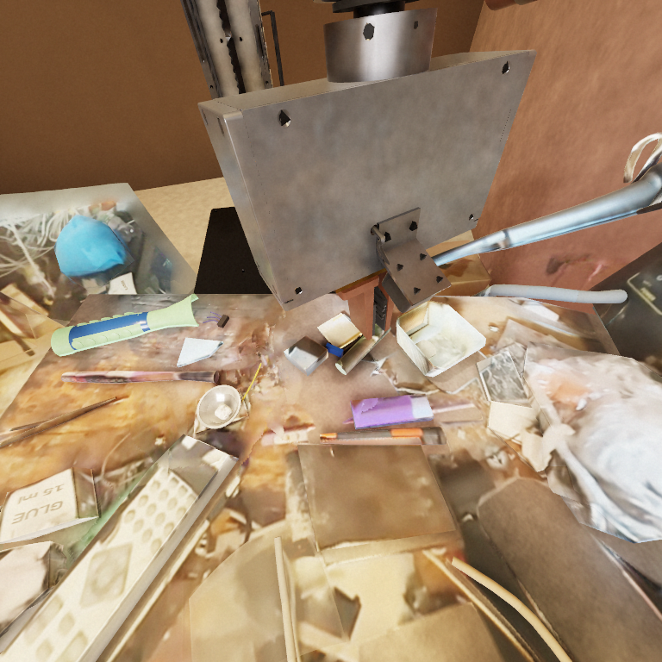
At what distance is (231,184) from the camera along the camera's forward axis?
112 millimetres

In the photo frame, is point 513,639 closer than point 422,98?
No

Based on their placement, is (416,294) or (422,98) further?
(416,294)

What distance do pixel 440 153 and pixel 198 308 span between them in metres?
0.279

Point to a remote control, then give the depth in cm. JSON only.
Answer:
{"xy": [140, 558], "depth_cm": 16.2}

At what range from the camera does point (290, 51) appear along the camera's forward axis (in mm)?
1410

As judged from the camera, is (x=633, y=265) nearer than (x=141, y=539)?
No

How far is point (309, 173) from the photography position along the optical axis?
9.9cm

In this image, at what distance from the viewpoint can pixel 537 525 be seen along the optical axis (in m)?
0.184

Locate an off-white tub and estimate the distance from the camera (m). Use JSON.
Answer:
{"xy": [449, 342], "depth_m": 0.262}

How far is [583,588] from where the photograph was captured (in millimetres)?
167

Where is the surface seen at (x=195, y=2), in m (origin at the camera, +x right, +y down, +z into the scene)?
(-0.256, -0.621, 0.485)

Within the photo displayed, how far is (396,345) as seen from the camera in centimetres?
26.6

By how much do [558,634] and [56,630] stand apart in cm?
29.4

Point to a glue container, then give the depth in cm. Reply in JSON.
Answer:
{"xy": [64, 501], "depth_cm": 18.4}

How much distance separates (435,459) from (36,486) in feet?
0.982

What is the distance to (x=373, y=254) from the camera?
0.143 metres

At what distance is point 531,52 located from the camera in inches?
4.48

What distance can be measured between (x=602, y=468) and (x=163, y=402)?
0.340 m

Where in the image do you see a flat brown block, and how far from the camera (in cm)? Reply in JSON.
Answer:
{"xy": [394, 477], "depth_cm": 19.2}

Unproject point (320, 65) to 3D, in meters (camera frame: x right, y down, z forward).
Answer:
(-0.062, -1.534, 1.488)
